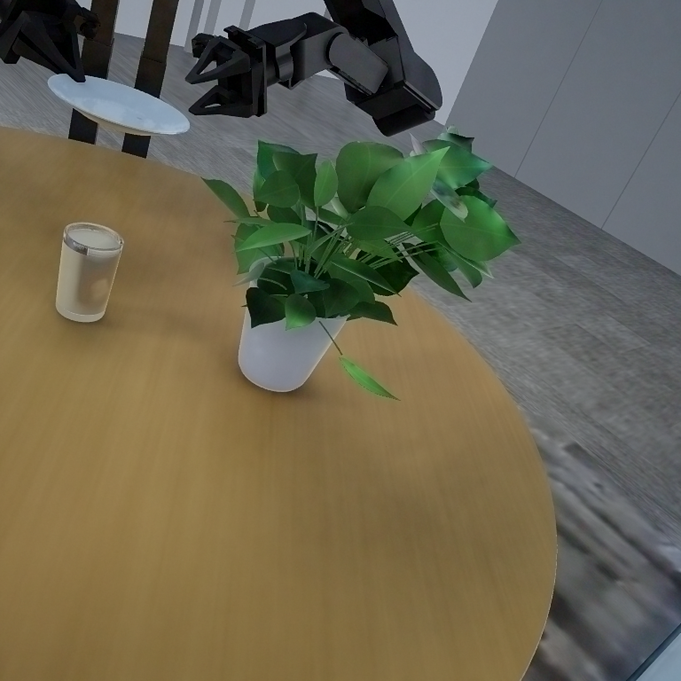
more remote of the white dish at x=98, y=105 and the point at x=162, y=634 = white dish at x=98, y=105
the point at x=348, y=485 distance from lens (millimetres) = 632
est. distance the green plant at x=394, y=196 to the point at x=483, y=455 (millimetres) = 308
